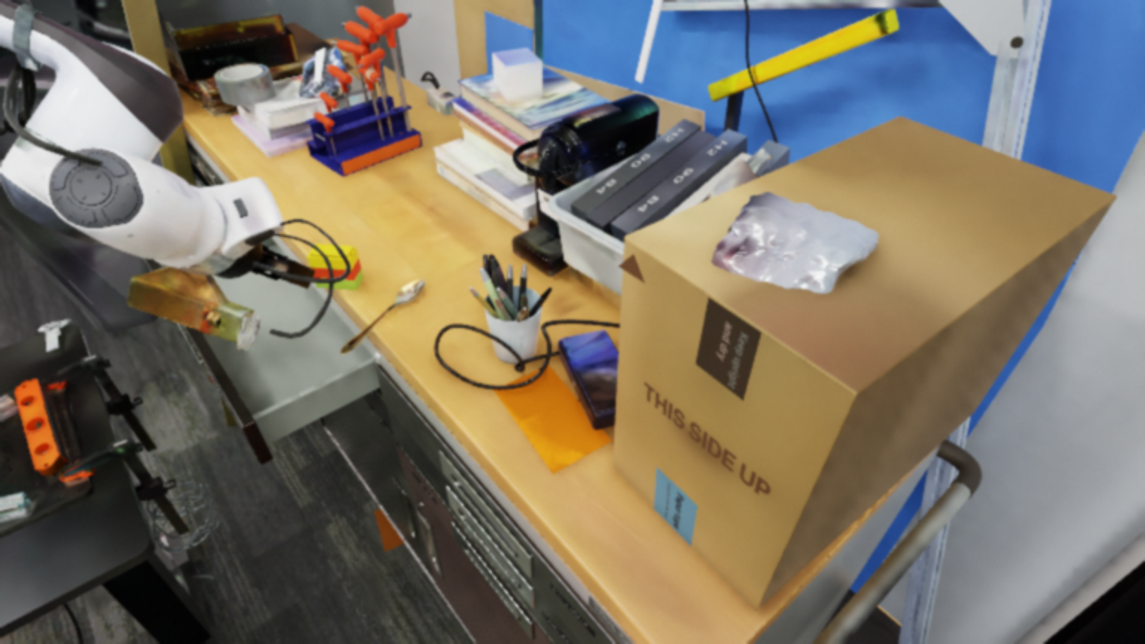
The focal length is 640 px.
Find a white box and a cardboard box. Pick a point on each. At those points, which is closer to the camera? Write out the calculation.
White box: pixel (518, 73), depth ~ 105.4 cm
Cardboard box: pixel (940, 270), depth ~ 50.4 cm
Depths: 50.4 < 105.4
Closer to the camera: cardboard box
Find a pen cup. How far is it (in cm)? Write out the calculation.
Pixel: (521, 342)
Edges: (492, 335), (537, 332)
Apparent size = sqrt((537 - 492)**2 + (335 - 332)**2) = 45 px
Actual size ~ 5.9 cm
Depth = focal length * actual size / apparent size = 640 * 5.9 / 45 = 83.9 cm
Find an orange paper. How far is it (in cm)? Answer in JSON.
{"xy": [550, 427], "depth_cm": 77.6}
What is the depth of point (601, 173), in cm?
95.0
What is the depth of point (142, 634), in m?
1.494
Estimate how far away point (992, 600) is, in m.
1.298
